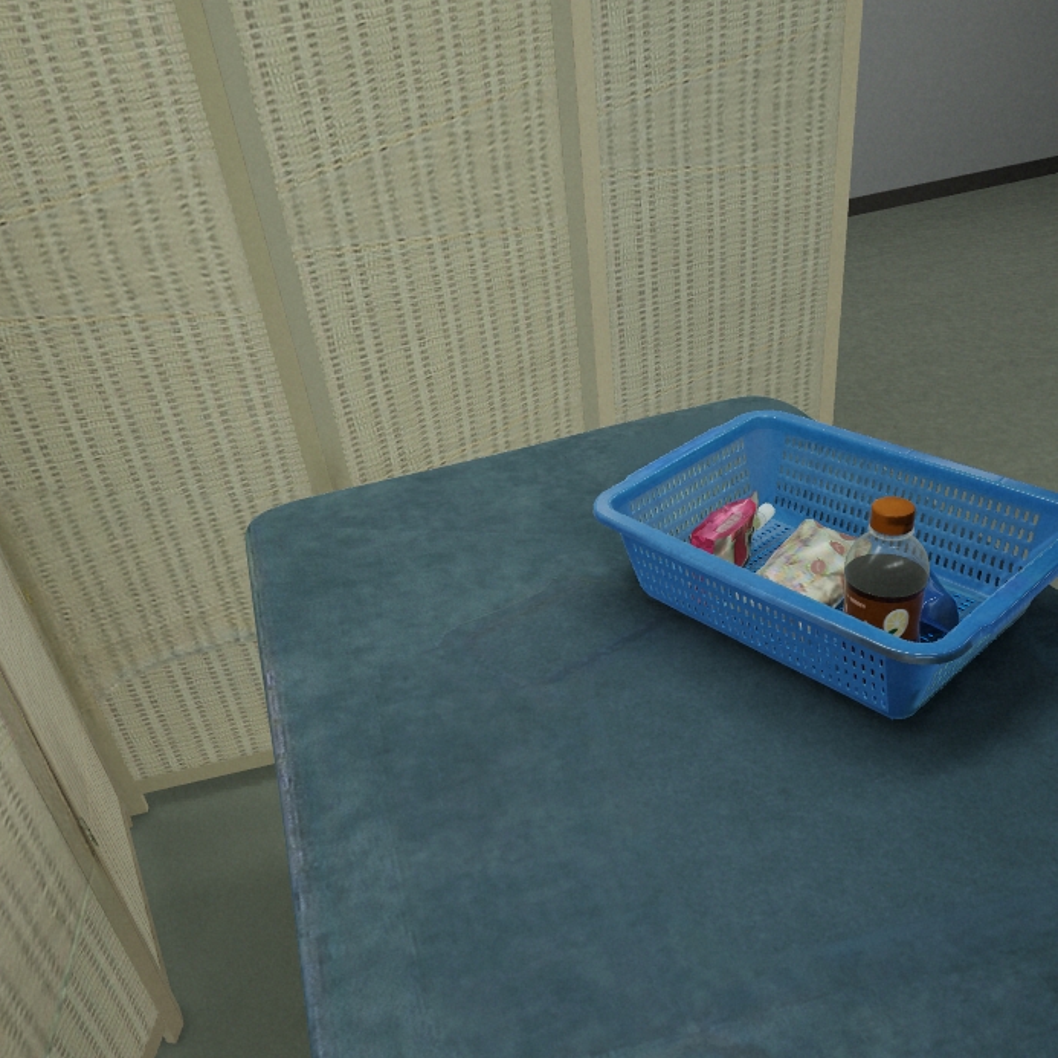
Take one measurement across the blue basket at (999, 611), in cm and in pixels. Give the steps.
True span ≈ 35.5 cm
Edges: (601, 493), (1018, 618)
Apparent span = √((1018 − 601)² + (618 − 493)²) = 435 px
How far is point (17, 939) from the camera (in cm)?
106.8
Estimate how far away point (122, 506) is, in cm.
150.1
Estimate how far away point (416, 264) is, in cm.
145.8
